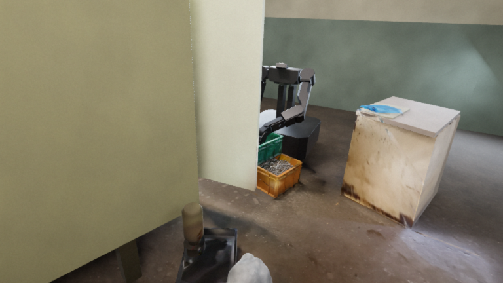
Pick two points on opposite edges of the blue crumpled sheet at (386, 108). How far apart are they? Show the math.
Physical span ≈ 22.8 cm
Endpoints: (364, 108), (401, 109)
Span in pixels = √((401 - 364)² + (109 - 108)²) = 37 px
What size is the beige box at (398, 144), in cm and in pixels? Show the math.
Physical span ≈ 82.9 cm
Endpoints: (377, 213), (412, 100)
Span in pixels = √((412 - 377)² + (213 - 100)²) = 118 px
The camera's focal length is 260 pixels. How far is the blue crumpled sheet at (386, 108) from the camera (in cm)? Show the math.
Depth = focal length × physical span / span in pixels = 260 × 22.8 / 37 = 160.2 cm
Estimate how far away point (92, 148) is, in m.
0.86
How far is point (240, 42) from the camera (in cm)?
114.2
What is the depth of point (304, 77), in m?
2.05
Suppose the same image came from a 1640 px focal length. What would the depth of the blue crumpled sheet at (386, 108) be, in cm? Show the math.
Depth = focal length × physical span / span in pixels = 1640 × 22.8 / 37 = 1010.6 cm
